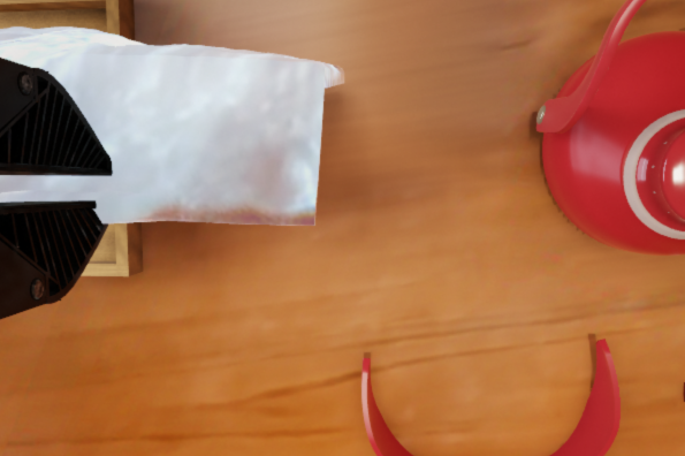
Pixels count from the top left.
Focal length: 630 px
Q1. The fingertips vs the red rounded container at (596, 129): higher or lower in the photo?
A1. In the photo, the fingertips appear lower than the red rounded container at (596, 129).

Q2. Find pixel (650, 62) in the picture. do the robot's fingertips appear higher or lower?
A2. In the picture, the robot's fingertips appear lower than pixel (650, 62).

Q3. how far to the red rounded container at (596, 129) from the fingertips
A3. The gap from the gripper tips to the red rounded container at (596, 129) is around 27.5 cm.

